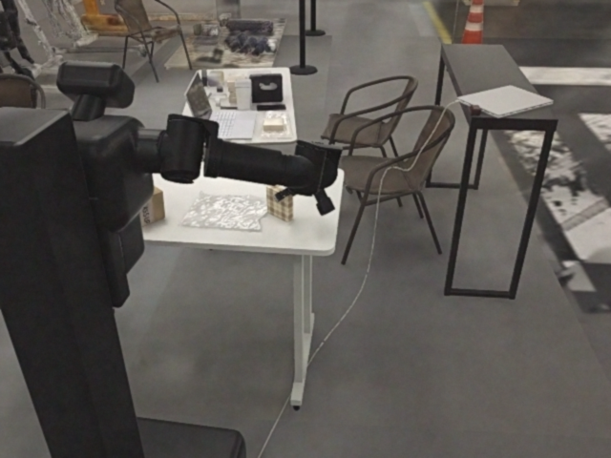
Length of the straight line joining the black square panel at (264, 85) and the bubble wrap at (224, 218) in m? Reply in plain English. Looks like 1.44 m.
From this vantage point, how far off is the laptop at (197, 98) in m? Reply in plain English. 2.86 m or so.
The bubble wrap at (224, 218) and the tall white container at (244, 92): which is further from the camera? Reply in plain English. That would be the tall white container.
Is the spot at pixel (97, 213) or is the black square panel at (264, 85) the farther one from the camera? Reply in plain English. The black square panel at (264, 85) is the farther one.
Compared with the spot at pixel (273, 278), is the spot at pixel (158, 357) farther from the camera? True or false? False.
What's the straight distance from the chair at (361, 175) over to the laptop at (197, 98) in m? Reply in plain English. Roughly 0.93 m in a straight line.
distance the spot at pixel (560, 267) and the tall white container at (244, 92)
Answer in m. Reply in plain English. They're about 1.92 m apart.
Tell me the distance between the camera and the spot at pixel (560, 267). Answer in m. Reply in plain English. Close to 3.08 m.
